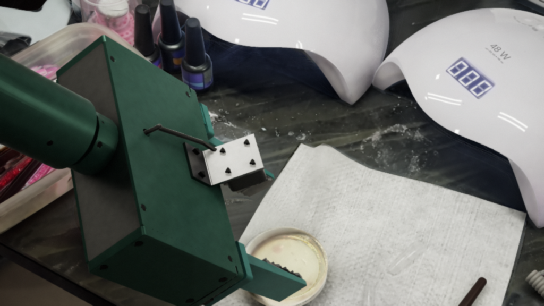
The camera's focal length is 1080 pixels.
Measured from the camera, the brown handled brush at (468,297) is 76.8cm away.
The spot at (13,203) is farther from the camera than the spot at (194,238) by 16.3cm.
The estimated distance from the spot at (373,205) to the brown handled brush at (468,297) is 10.6cm.
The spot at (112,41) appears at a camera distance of 66.8cm.
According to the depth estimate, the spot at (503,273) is 78.9cm from the camera.
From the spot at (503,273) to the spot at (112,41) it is 33.3cm.
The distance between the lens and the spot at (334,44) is 85.7cm.
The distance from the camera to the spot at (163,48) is 89.4cm.
